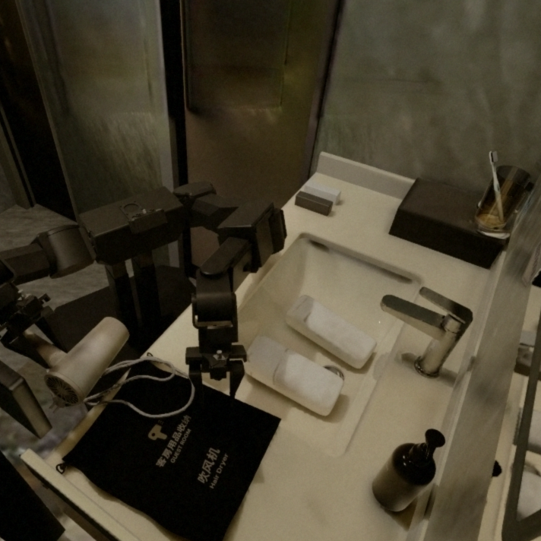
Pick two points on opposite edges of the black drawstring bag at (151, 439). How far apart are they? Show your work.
Actual size ~ 29.0 cm
Edge pixels: (99, 414), (249, 486)
Size in the image = sqrt((249 - 99)**2 + (486 - 414)**2) = 166 px
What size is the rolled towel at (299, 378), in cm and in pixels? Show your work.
Actual size ~ 21.6 cm
Edge pixels: (247, 350), (337, 399)
Size in the image = sqrt((337 - 247)**2 + (399 - 350)**2) = 102 px
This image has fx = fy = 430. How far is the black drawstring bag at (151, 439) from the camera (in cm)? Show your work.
Distance from the camera = focal length * actual size / size in the image = 430 * 29.0 / 166 = 75.1 cm
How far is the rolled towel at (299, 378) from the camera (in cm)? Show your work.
Distance from the camera = focal length * actual size / size in the image = 430 * 21.6 / 102 = 91.1 cm
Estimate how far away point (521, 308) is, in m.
0.645
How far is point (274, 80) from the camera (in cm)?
134.7
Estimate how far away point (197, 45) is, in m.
1.422
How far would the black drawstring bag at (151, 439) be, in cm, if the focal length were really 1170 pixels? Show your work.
Distance from the camera = focal length * actual size / size in the image = 1170 * 29.0 / 166 = 204.4 cm
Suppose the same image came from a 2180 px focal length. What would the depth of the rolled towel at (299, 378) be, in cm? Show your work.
Distance from the camera = focal length * actual size / size in the image = 2180 * 21.6 / 102 = 461.6 cm
